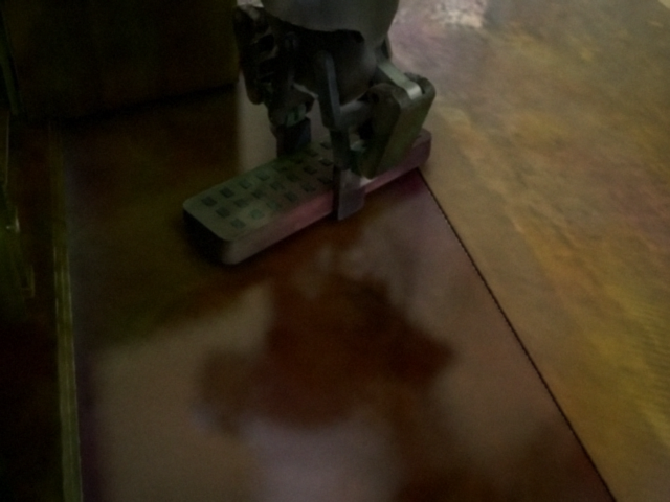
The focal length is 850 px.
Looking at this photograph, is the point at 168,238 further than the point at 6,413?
Yes

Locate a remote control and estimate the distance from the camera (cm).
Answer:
[280,185], 49.0 cm

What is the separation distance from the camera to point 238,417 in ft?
1.276

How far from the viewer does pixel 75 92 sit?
559 mm

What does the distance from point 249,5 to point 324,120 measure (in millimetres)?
86

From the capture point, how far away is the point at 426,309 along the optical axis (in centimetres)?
45.0

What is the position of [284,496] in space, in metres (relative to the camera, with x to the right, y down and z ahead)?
(-0.022, 0.104, 0.359)

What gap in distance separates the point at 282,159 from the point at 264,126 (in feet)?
0.246

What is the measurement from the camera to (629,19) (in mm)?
766

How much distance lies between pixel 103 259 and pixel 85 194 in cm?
6.4

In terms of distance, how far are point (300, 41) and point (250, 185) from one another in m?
0.088

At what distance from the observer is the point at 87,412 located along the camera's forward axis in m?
0.387

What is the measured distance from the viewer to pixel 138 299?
0.444m

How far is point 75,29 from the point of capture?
534 mm

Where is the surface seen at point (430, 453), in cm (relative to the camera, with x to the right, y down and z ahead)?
(4.3, 9.1, 37.9)

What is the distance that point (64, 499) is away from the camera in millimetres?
346

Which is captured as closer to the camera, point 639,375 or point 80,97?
point 639,375

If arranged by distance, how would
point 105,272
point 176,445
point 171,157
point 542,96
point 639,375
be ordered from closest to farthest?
1. point 176,445
2. point 639,375
3. point 105,272
4. point 171,157
5. point 542,96
